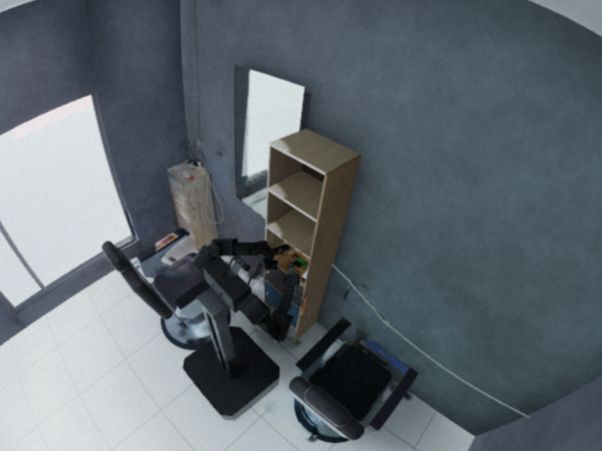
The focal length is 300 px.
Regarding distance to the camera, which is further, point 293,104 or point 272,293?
point 272,293

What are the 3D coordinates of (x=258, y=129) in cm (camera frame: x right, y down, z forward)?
(-29.2, -65.4, 195.4)

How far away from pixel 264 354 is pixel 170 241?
118.1 cm

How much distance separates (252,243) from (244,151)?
30.58 inches

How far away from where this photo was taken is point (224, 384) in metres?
2.002

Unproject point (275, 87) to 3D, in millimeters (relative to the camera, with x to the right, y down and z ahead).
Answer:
(-156, -827, 1662)

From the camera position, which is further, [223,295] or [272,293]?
[272,293]

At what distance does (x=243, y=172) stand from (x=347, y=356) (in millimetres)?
1596

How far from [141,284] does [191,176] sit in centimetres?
141.5

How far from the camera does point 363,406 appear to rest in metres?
1.657

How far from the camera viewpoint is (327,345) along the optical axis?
177.4 centimetres

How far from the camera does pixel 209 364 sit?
6.905 ft

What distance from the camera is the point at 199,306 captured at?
2.078 meters

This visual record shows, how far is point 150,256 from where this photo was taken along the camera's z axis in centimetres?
216.8

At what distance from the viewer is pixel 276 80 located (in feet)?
5.345

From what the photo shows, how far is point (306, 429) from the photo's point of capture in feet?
6.569
